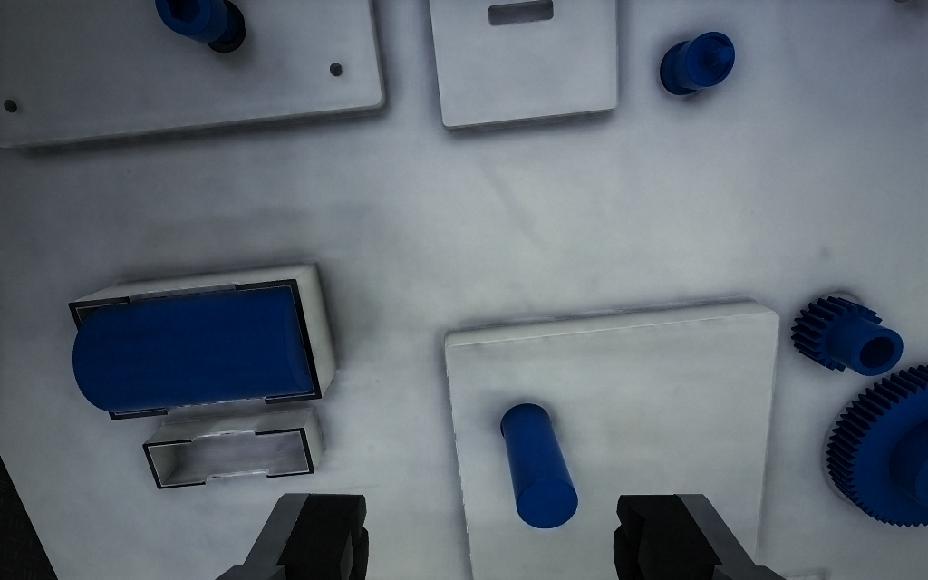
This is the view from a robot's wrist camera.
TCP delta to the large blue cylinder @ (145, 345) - Left by 90 millimeters, up by 18 millimeters, forward by 41 millimeters.
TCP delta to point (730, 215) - Right by 80 millimeters, up by 49 millimeters, forward by 75 millimeters.
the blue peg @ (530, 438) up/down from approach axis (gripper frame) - Down by 11 millimeters.
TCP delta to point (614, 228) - Right by 43 millimeters, up by 45 millimeters, forward by 74 millimeters.
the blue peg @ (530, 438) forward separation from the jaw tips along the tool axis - 42 millimeters.
